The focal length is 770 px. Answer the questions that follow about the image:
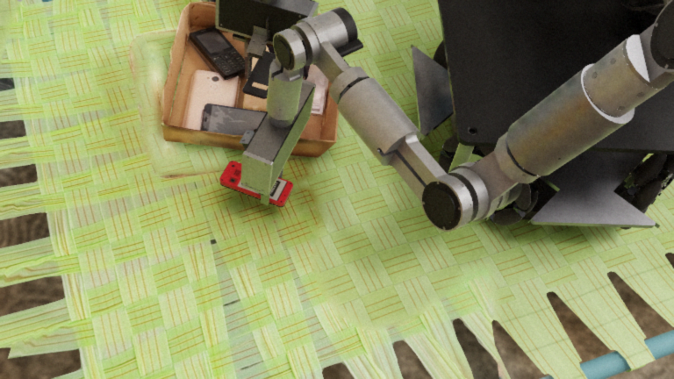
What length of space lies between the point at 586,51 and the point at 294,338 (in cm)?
59.7

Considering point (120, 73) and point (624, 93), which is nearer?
point (624, 93)

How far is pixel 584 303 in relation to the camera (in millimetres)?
1228

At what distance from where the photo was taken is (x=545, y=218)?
1.146 meters

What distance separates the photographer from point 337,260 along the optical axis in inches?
49.11

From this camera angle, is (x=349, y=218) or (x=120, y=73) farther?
(x=120, y=73)

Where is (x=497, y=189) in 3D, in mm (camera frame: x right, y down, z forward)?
(180, 0, 865)

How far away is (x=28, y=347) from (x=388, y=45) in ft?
2.835

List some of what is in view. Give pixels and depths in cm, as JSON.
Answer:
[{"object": "cardboard box", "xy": [194, 15], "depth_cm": 147.4}, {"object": "black keypad phone", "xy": [214, 53], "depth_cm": 144.5}]

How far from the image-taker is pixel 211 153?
1.342 m

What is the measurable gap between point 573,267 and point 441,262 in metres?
0.222

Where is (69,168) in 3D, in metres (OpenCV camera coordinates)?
(-0.448, -0.035, 1.291)

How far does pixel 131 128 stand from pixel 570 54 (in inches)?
29.33

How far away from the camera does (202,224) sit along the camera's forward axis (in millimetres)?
1260

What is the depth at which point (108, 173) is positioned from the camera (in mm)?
1296

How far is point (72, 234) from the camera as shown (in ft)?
4.003

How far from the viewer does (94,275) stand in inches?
46.73

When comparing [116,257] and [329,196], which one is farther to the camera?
[329,196]
